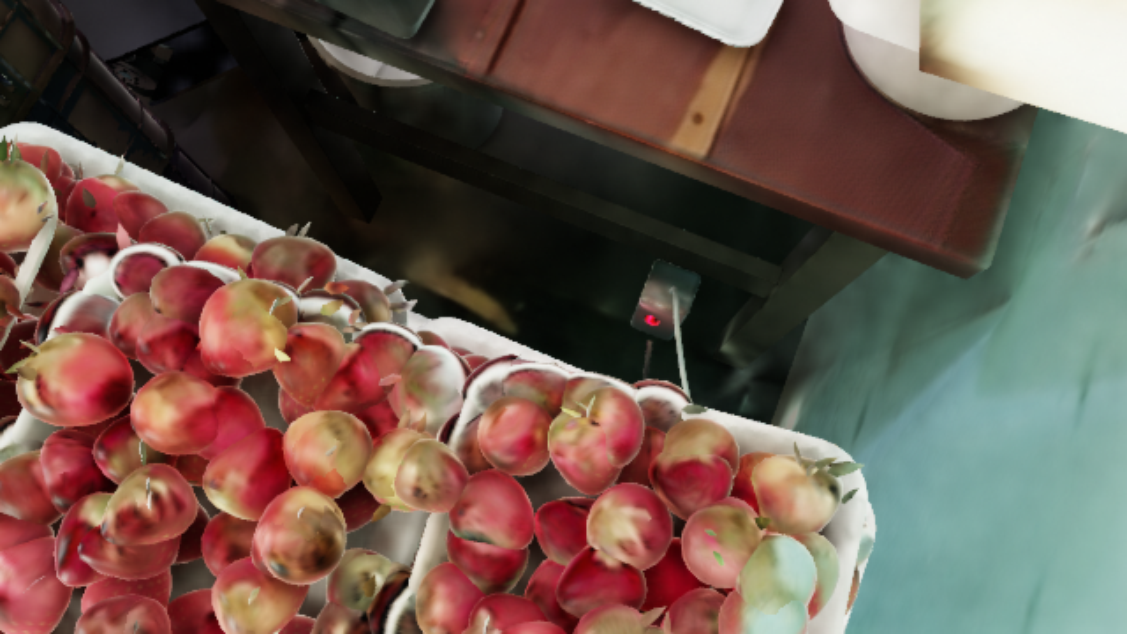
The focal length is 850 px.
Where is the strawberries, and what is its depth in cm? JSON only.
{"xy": [178, 432], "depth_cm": 28.4}
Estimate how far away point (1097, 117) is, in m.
0.418
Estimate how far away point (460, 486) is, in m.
0.294
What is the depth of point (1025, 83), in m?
0.413
